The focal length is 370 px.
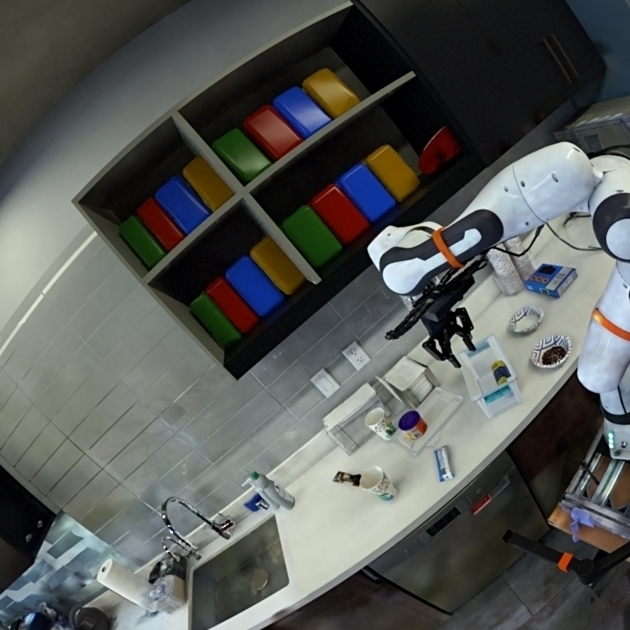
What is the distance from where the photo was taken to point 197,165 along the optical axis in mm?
1026

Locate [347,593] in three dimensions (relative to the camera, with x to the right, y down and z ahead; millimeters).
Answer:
(114, 950, 1010)

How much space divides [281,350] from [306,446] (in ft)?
1.42

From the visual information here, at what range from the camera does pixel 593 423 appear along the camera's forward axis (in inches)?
44.27

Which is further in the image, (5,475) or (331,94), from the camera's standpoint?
(5,475)

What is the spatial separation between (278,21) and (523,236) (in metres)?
1.44

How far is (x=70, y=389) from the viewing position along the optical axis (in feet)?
4.04

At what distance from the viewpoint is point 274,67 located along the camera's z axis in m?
1.06

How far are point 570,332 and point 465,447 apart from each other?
55.6cm

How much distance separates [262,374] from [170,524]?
70.1 cm

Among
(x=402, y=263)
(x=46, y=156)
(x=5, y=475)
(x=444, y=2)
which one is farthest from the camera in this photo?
(x=5, y=475)

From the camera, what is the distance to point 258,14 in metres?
1.12

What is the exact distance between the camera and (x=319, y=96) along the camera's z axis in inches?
41.55

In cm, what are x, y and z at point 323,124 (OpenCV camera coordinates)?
(2.8, -60.4, 106.4)

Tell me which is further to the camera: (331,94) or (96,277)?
(96,277)

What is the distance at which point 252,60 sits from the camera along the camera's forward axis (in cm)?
89.2

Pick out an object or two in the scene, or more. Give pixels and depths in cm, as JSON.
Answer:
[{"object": "patterned dish", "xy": [535, 359], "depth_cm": 107.9}, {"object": "dishwasher door", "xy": [476, 549], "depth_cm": 106.4}, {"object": "blue biscuit box", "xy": [550, 274], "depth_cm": 133.0}, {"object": "paper cup", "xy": [373, 483], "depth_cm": 112.1}, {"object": "napkins", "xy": [414, 376], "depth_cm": 135.3}, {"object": "dish soap bottle", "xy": [281, 493], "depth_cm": 134.1}]

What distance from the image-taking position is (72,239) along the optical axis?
1.15m
